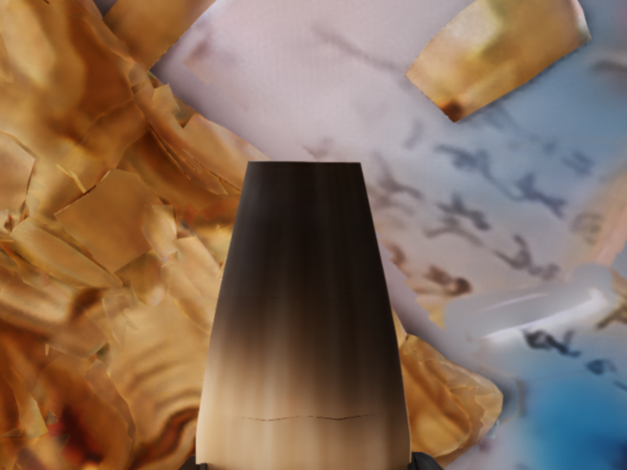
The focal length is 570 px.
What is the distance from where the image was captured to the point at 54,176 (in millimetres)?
146

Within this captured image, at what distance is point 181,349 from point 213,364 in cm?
10.1

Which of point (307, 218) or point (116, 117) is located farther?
point (116, 117)

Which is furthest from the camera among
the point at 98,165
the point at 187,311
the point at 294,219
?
the point at 187,311

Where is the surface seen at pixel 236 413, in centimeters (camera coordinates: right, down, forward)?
(-1.1, 2.6, 8.3)

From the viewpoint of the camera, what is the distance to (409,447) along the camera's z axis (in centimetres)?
8.6

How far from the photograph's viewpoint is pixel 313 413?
0.271 feet

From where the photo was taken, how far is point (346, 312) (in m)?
0.078

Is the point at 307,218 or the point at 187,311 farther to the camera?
the point at 187,311

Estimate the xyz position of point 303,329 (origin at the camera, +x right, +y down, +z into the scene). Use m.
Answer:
(-0.001, 0.013, 0.080)

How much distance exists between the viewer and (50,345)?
0.175 metres

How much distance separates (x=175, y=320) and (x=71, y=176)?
0.054m

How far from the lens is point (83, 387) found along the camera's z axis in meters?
0.173

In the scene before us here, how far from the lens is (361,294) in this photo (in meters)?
0.078

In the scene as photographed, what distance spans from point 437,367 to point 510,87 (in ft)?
0.325

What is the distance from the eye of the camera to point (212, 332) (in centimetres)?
8.2

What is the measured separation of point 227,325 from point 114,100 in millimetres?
111
